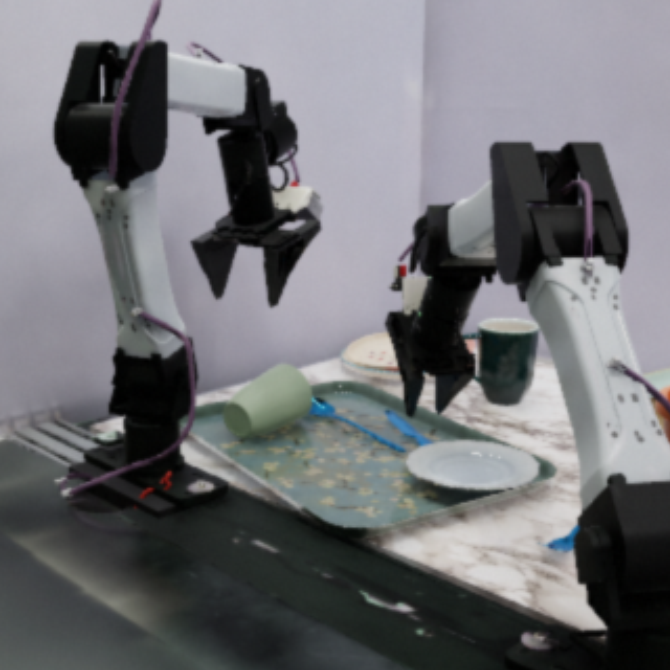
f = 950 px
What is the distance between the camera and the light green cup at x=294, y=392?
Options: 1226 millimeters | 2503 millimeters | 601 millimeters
1226 millimeters

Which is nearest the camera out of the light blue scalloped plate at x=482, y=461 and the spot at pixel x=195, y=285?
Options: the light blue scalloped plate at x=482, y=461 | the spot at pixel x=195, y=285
the light blue scalloped plate at x=482, y=461

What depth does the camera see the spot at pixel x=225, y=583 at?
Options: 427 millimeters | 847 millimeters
847 millimeters

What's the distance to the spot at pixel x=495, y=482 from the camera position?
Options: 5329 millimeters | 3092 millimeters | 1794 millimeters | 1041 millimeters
1041 millimeters

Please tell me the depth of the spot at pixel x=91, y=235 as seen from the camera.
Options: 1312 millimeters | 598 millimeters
1312 millimeters

